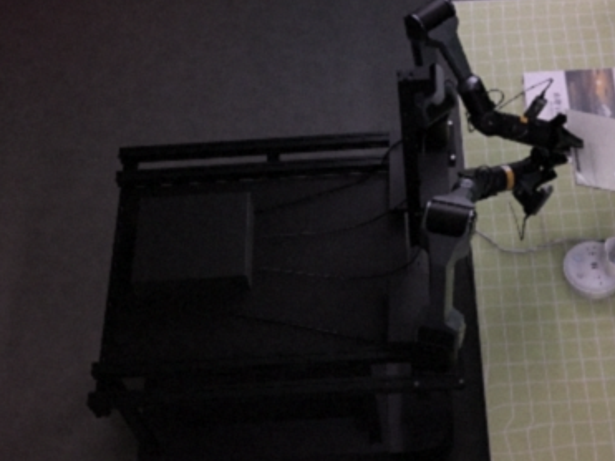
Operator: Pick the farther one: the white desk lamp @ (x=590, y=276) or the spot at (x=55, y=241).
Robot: spot at (x=55, y=241)
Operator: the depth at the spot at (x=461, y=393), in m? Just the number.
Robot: 3.11
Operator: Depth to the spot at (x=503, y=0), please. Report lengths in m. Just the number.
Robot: 2.91
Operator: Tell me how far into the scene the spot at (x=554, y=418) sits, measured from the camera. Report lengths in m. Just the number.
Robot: 2.25
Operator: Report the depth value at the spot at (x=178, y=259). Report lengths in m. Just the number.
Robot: 2.53
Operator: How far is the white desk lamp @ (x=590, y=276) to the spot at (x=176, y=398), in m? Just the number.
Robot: 0.93
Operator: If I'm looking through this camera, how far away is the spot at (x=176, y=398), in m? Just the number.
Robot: 2.39
